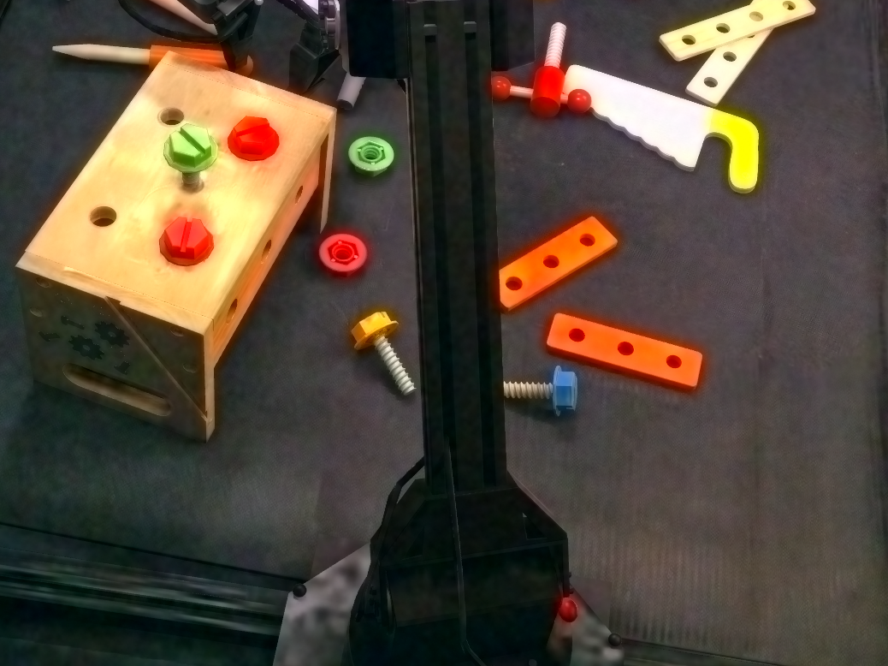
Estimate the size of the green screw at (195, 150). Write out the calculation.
Actual size: about 3.3 cm
Edges: (173, 167), (213, 138)
Size in the image = sqrt((213 - 173)^2 + (167 - 138)^2) = 49 px
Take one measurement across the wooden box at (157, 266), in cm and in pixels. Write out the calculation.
Actual size: about 23.9 cm
Edges: (86, 399), (259, 81)
Size in the image = sqrt((259 - 86)^2 + (399 - 81)^2) = 362 px
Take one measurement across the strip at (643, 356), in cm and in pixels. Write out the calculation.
Actual size: about 10.9 cm
Edges: (550, 330), (698, 372)
Size in the image = sqrt((698 - 550)^2 + (372 - 330)^2) = 154 px
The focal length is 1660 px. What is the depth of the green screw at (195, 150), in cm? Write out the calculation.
Depth = focal length * actual size / size in the image = 1660 * 3.3 / 49 = 111.8 cm
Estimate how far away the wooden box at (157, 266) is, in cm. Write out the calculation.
Depth = focal length * actual size / size in the image = 1660 * 23.9 / 362 = 109.6 cm
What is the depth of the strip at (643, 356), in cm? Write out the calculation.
Depth = focal length * actual size / size in the image = 1660 * 10.9 / 154 = 117.5 cm
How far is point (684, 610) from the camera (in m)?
1.06
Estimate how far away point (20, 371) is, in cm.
110.9
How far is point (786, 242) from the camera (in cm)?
128.1
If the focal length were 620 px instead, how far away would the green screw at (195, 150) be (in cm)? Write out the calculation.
Depth = focal length * actual size / size in the image = 620 * 3.3 / 49 = 41.8 cm
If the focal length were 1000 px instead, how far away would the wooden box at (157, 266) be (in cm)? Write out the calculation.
Depth = focal length * actual size / size in the image = 1000 * 23.9 / 362 = 66.0 cm
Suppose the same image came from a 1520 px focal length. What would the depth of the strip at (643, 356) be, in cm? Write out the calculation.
Depth = focal length * actual size / size in the image = 1520 * 10.9 / 154 = 107.6 cm
